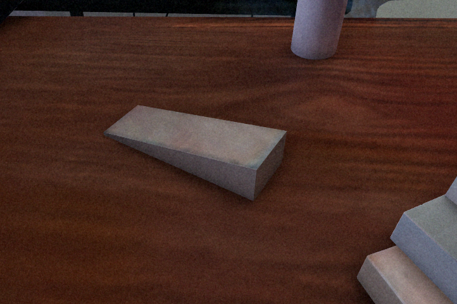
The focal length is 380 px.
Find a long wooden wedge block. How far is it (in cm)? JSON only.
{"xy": [217, 161], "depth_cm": 16.7}
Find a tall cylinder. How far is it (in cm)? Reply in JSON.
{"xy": [324, 23], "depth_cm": 23.4}
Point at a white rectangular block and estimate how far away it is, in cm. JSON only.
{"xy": [431, 225], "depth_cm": 12.1}
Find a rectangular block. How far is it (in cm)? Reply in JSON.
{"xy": [407, 291], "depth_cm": 12.2}
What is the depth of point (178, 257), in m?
0.15
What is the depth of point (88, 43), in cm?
28.4
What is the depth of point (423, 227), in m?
0.12
